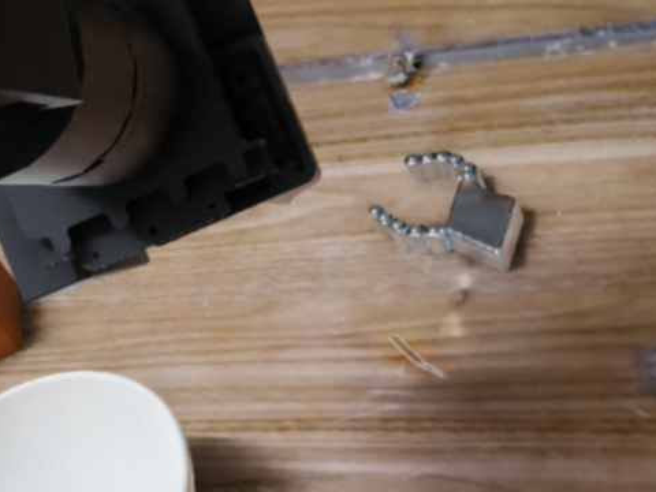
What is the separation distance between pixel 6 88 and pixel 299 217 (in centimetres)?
42.9

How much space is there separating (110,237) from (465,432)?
20.2cm

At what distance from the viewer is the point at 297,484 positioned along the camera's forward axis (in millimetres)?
582

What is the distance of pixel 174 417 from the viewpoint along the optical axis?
1.783 ft

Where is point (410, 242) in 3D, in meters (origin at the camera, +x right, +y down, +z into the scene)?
(0.039, -0.002, 0.644)

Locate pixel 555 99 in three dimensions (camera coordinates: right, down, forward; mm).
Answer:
(113, -73, 686)

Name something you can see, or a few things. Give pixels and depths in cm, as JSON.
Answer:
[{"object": "silver block", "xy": [468, 223], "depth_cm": 63.0}]

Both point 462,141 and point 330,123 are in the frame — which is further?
point 330,123

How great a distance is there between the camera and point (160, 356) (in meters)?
0.663

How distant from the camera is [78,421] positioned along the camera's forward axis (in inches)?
23.27

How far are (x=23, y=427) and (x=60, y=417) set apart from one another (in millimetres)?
17

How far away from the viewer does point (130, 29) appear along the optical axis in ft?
1.235

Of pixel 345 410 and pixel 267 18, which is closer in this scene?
pixel 345 410

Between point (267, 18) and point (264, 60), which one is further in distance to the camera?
point (267, 18)

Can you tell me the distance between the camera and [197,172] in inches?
16.82

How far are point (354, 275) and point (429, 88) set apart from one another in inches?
5.04

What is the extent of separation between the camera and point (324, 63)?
0.773 m

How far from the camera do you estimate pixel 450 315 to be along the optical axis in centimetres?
61.6
